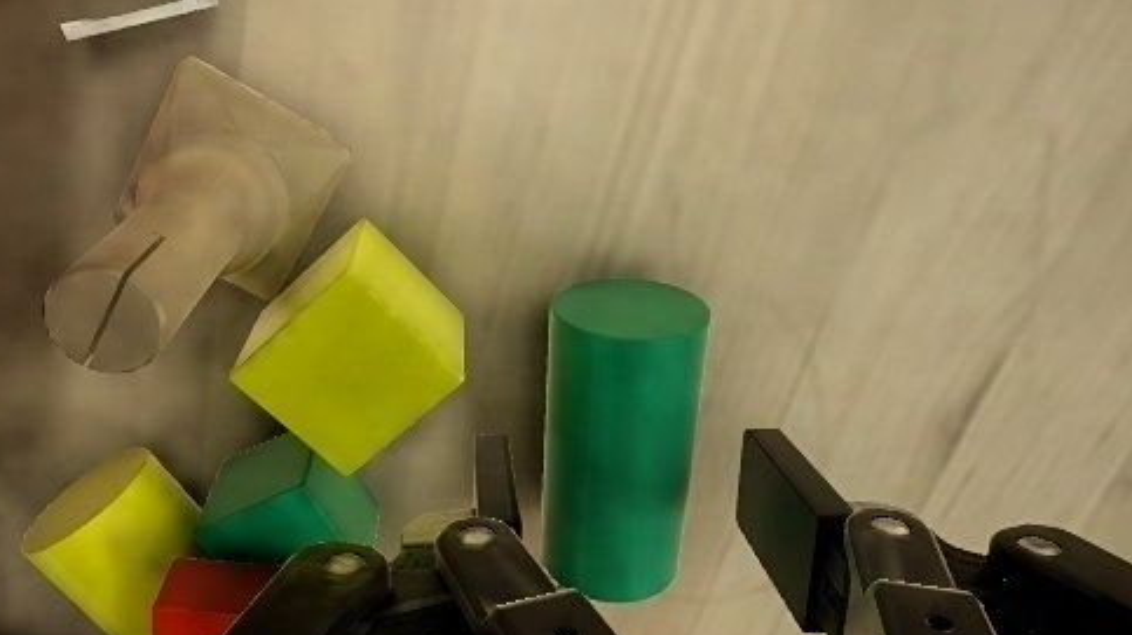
Camera distance of the green cylinder block at x=624, y=420?
A) 44.1 centimetres
B) 21.5 centimetres
C) 15.0 centimetres
D) 30.8 centimetres
Answer: C
How long is the green cylinder block at x=624, y=420 at its longest point?
A) 3.0 centimetres
B) 6.5 centimetres
C) 14.3 centimetres
D) 31.3 centimetres
Answer: B
Find the distance between the beige peg at x=223, y=148 and the yellow cube at x=315, y=369.
A) 6.7 centimetres
B) 3.9 centimetres
C) 11.5 centimetres
Answer: B
check: width of the yellow cube at x=315, y=369 < 6.6 centimetres?
A) No
B) Yes
Answer: B
Does the green cylinder block at x=624, y=420 measure wider than 1 centimetre across?
A) Yes
B) No
Answer: A
